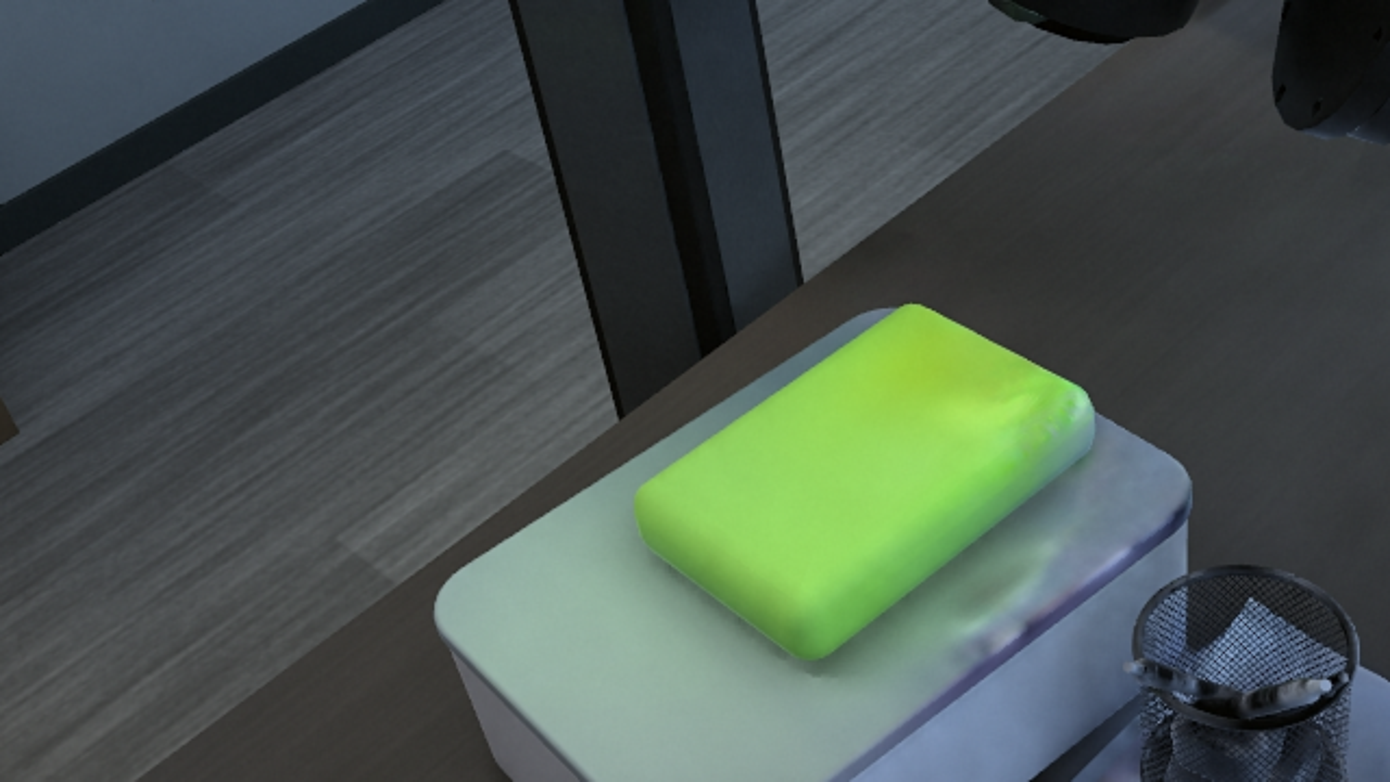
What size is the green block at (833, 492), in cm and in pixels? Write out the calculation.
Actual size ≈ 18.6 cm
Edge pixels: (706, 592), (1013, 353)
Size in pixels = √((1013 - 706)² + (592 - 353)²) = 389 px
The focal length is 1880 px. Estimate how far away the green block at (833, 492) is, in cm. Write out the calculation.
Depth = focal length × actual size / size in pixels = 1880 × 18.6 / 389 = 89.9 cm
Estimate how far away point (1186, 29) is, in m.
1.351
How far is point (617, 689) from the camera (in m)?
0.817
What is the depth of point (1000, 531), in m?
0.850
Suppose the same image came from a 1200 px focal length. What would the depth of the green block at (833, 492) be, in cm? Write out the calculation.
Depth = focal length × actual size / size in pixels = 1200 × 18.6 / 389 = 57.4 cm
